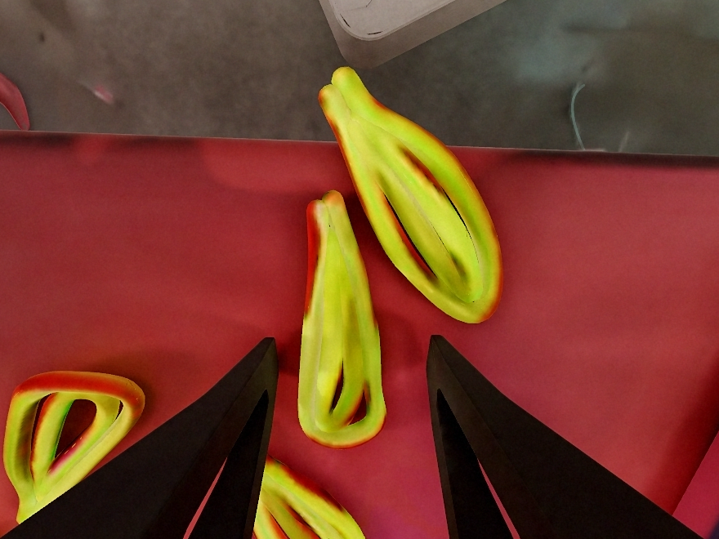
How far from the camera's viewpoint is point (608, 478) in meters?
0.055

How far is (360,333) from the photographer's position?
0.108 meters

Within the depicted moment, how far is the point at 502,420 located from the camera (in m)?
0.068

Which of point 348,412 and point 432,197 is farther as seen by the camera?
point 348,412

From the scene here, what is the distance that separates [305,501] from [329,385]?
0.171ft

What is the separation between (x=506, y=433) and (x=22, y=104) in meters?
1.018

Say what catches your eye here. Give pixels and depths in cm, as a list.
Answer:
- yellow loop petal (336, 334): 10.2 cm
- red curved crescent (12, 104): 72.7 cm

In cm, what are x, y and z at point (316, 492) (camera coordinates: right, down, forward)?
(-1.5, 7.6, 12.8)

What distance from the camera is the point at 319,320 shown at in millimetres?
104

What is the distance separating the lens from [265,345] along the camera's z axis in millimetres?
103

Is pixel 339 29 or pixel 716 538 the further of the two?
pixel 339 29

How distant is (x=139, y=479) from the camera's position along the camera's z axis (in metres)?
0.055

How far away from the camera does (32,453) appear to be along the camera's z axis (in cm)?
11.8

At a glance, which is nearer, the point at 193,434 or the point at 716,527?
the point at 193,434

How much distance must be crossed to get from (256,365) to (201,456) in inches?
1.21

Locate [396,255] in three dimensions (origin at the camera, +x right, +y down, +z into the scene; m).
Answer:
(0.010, -0.004, 0.100)

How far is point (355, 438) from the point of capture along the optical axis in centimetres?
11.5

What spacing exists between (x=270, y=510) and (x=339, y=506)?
23mm
